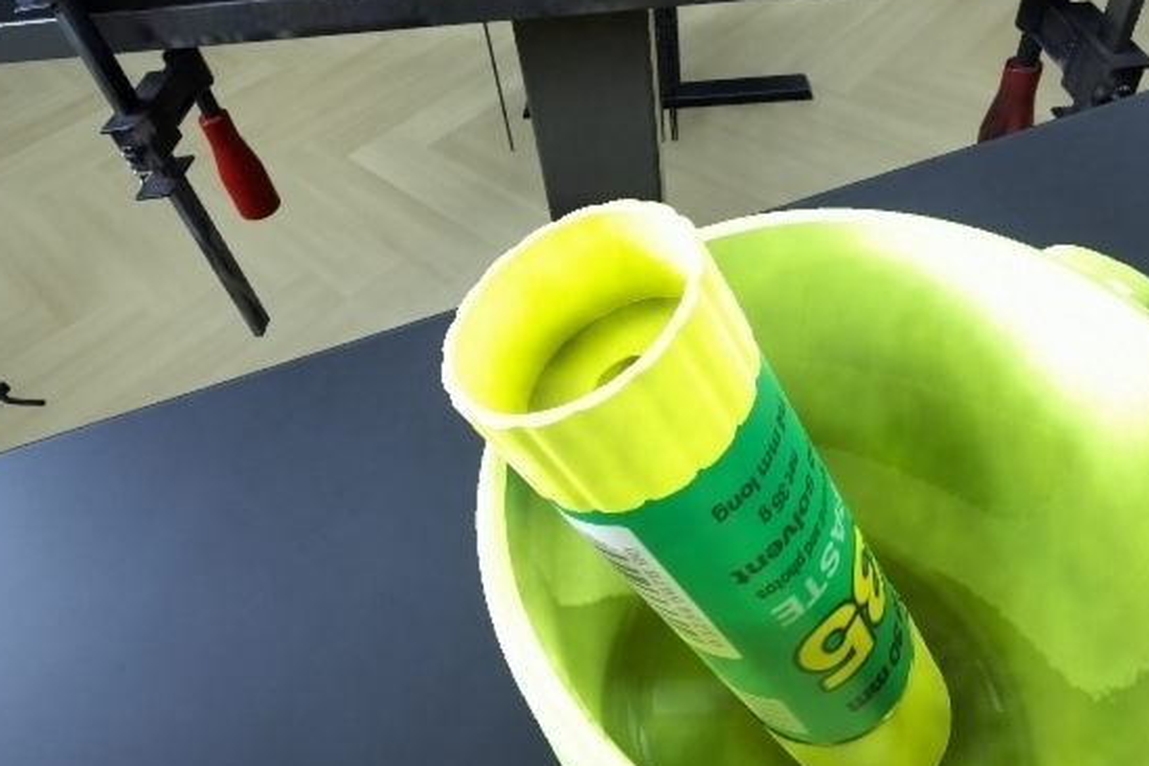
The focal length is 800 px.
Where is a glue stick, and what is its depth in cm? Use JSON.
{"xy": [564, 350], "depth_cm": 10.0}
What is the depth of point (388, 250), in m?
1.432
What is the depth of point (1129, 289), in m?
0.119
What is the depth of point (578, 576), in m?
0.129
